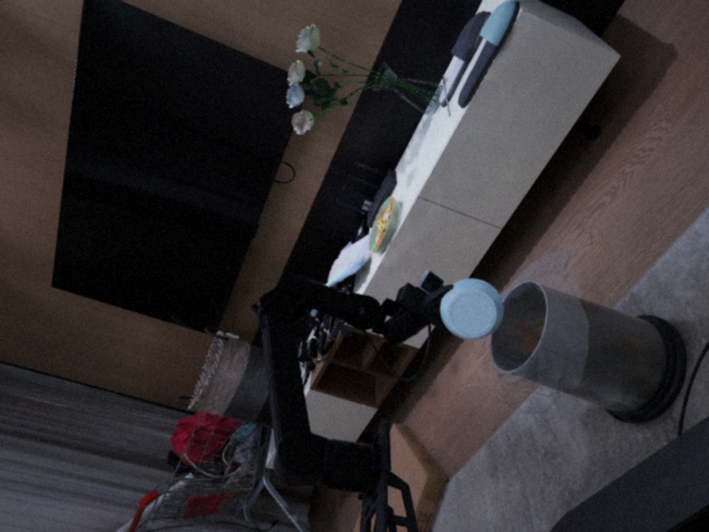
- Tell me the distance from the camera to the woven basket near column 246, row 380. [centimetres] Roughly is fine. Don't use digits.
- two hundred twenty-six centimetres
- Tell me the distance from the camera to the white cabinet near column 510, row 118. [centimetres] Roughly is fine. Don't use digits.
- one hundred forty-nine centimetres
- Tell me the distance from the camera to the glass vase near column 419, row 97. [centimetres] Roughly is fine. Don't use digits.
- one hundred seventy-three centimetres
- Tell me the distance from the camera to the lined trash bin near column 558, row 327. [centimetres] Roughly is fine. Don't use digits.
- ninety-five centimetres
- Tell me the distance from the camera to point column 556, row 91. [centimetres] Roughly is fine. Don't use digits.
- one hundred forty-four centimetres
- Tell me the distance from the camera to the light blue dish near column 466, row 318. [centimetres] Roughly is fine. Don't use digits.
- ninety-nine centimetres
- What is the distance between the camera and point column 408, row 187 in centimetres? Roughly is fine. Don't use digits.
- one hundred seventy-six centimetres
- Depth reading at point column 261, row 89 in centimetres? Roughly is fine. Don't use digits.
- one hundred seventy-nine centimetres
